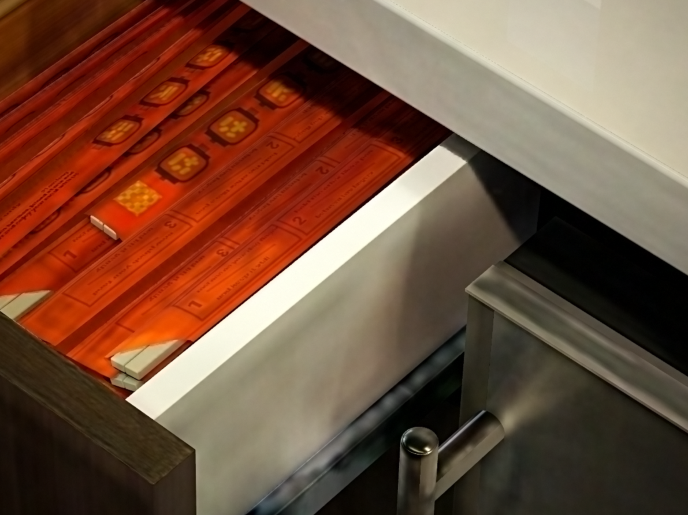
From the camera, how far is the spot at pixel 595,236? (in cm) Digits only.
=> 100.1
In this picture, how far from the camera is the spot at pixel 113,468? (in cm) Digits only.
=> 90.9
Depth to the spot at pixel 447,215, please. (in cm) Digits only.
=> 103.8
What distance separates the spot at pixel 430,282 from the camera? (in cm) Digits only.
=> 105.5
